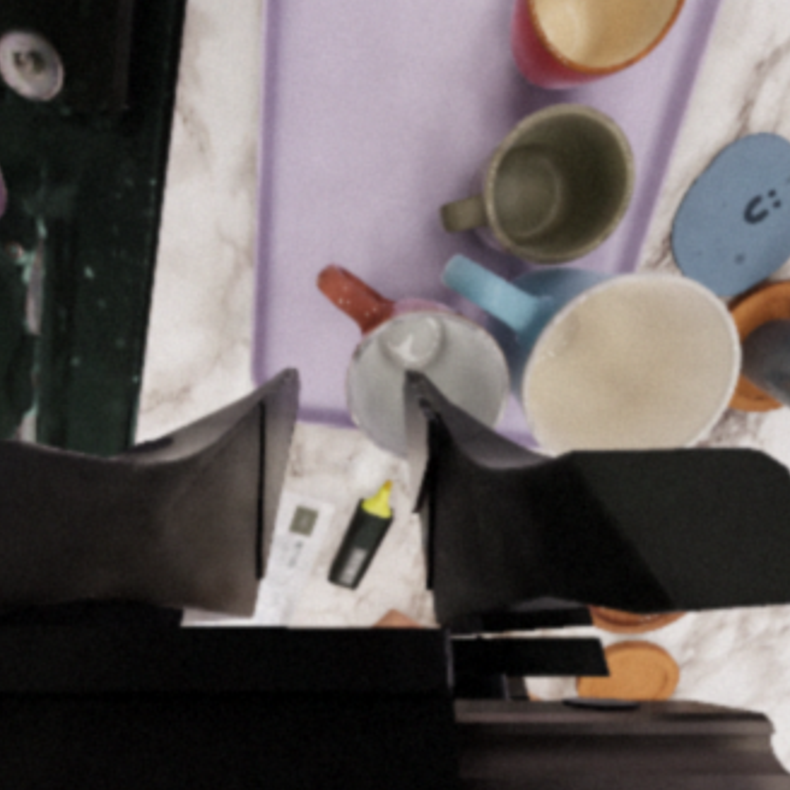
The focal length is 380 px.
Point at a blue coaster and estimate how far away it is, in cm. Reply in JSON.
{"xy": [767, 191], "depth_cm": 22.3}
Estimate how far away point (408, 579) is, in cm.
30.7
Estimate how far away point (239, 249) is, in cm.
22.8
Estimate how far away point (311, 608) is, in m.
0.314
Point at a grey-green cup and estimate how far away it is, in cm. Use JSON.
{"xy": [584, 186], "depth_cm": 20.0}
